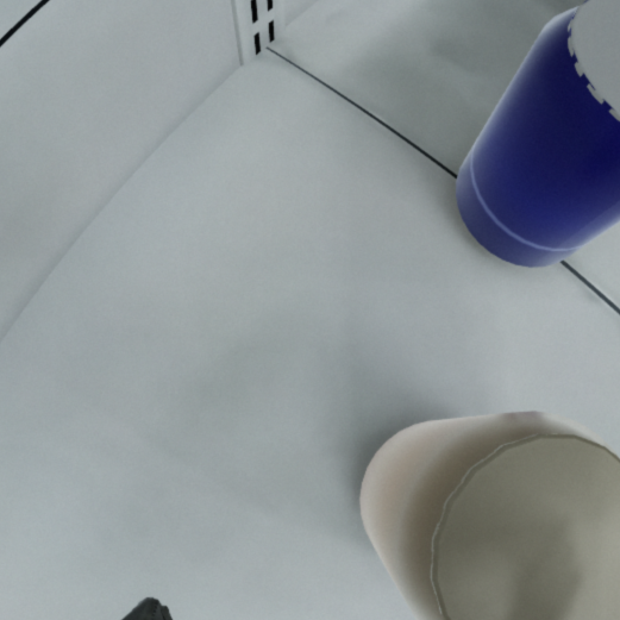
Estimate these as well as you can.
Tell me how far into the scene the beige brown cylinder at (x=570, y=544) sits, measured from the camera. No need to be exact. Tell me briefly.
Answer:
11 cm from the camera.
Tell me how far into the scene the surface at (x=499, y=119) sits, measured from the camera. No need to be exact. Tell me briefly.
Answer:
18 cm from the camera.
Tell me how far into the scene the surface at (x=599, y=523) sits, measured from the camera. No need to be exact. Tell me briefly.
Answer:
11 cm from the camera.
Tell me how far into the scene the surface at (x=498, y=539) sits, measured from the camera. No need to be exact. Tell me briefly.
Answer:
11 cm from the camera.
